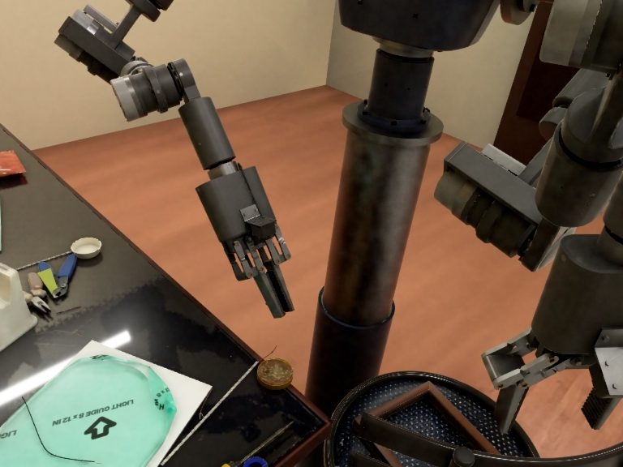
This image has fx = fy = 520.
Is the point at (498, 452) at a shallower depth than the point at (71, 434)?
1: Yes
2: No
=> 2
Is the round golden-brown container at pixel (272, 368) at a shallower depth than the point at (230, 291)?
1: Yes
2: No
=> 1
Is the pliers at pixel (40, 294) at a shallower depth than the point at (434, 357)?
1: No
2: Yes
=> 2
